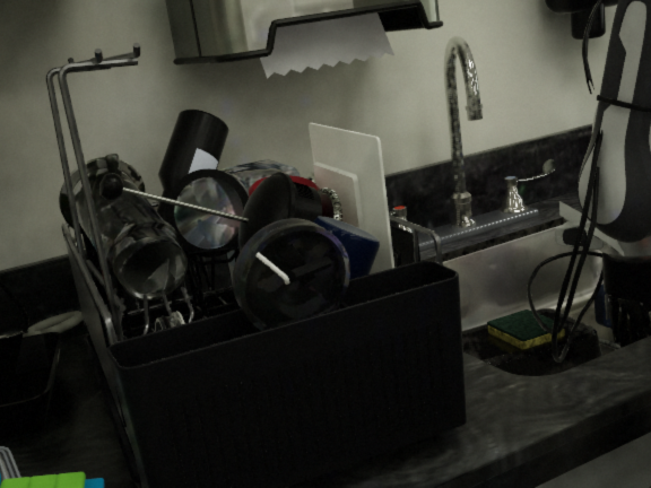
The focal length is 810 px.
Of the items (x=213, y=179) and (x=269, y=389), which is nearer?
(x=269, y=389)

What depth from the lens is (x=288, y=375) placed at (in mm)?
584

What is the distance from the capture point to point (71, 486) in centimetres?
54.7

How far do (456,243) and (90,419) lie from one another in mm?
624

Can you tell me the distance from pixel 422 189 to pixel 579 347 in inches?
14.17

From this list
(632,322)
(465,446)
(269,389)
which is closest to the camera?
(269,389)

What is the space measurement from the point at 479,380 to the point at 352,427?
21.0 cm

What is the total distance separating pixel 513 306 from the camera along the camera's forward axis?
49.11 inches

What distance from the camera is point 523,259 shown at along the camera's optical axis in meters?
1.25

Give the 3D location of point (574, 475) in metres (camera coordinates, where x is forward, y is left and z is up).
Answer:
(0.731, -0.224, -0.208)

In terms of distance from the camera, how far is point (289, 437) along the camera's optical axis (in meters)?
0.60

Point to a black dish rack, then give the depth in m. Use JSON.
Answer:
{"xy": [199, 393], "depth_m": 0.560}

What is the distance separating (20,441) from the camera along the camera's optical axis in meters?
0.79

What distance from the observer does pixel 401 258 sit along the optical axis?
75.9cm

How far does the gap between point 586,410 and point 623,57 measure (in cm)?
32.1

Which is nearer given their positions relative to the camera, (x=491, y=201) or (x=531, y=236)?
(x=531, y=236)

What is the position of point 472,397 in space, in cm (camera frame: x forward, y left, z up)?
(75.1, -13.7, -14.2)

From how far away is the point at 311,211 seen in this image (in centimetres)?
72.0
